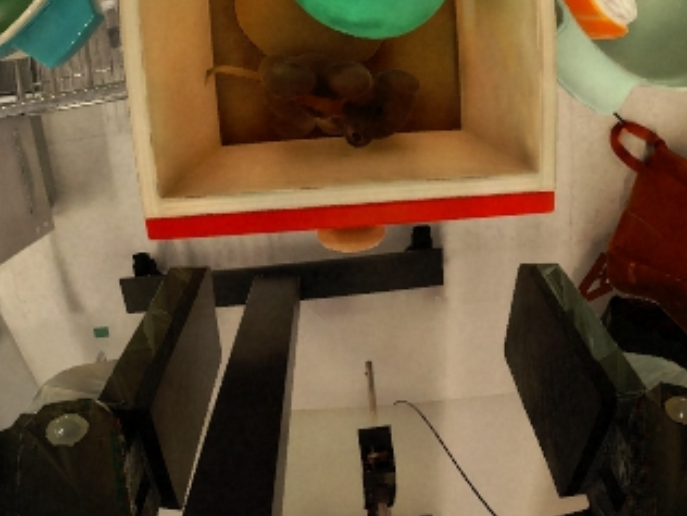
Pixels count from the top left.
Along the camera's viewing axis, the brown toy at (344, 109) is 18 cm out.
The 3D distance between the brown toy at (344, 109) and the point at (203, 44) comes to 6 cm.
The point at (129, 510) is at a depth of 4 cm.
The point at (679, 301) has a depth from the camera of 83 cm.
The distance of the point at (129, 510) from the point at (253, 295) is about 82 cm.
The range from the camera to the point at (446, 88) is 20 cm.
